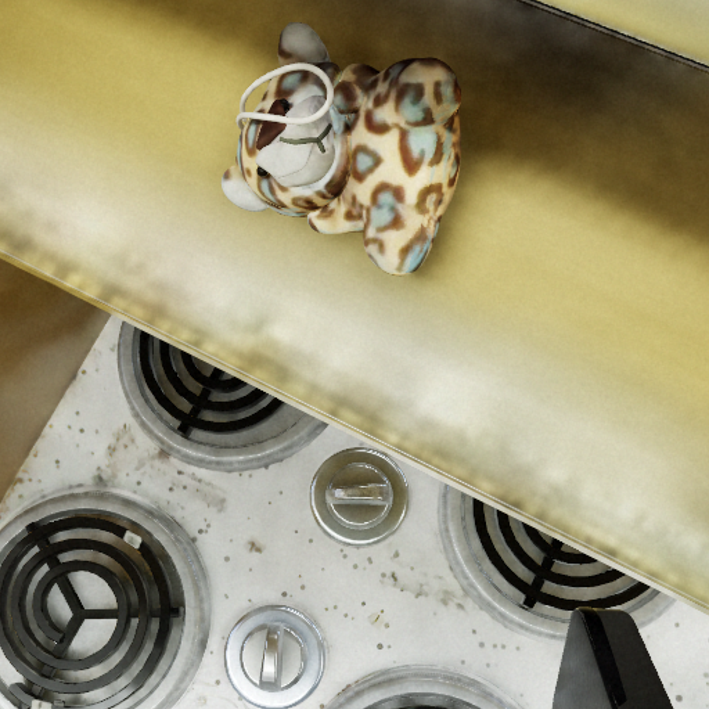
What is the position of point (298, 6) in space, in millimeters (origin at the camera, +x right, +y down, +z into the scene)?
(-18, -101, 262)

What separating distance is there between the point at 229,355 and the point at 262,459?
9.33 inches

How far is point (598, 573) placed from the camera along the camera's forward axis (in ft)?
1.426

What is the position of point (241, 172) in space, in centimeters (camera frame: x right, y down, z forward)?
(-3.1, -4.8, 23.3)

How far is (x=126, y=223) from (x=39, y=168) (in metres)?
0.033

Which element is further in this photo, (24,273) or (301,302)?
(24,273)

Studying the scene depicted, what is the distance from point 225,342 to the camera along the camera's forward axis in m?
0.232

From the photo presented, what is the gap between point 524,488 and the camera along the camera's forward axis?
0.218 m

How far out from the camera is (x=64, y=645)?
0.429 meters

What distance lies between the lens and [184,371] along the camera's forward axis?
48.0 cm

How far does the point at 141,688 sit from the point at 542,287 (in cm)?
31.7

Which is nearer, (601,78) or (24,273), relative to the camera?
(601,78)

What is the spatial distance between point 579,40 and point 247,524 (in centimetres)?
29.7

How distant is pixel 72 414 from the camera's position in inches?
18.91

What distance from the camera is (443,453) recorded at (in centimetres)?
22.1

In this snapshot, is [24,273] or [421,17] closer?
[421,17]

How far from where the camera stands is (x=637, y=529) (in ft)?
0.701
